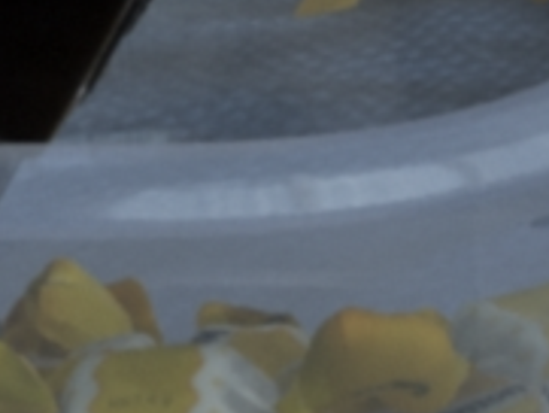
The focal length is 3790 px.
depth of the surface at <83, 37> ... 16.0 inches
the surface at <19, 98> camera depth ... 16.3 inches
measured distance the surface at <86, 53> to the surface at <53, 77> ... 0.2 inches
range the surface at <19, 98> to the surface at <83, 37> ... 0.5 inches
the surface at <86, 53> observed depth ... 16.0 inches
